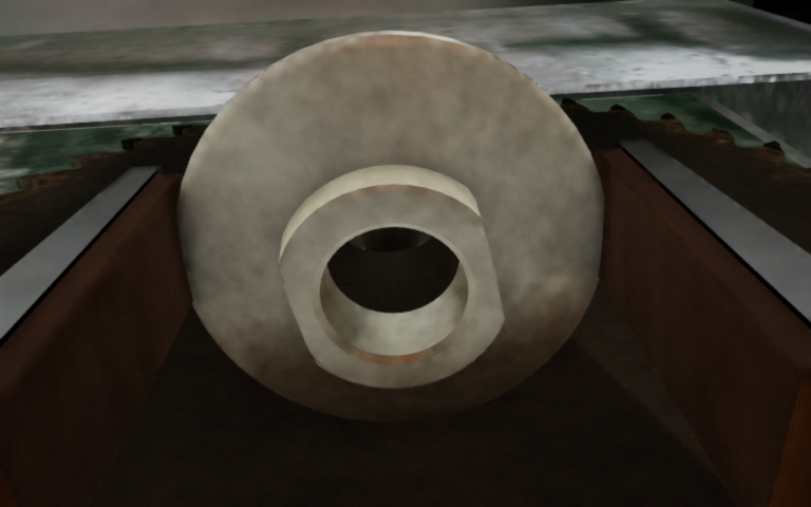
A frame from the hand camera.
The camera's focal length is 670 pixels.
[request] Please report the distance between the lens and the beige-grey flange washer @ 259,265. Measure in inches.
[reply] 3.1
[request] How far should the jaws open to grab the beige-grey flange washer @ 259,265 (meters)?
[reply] 0.050
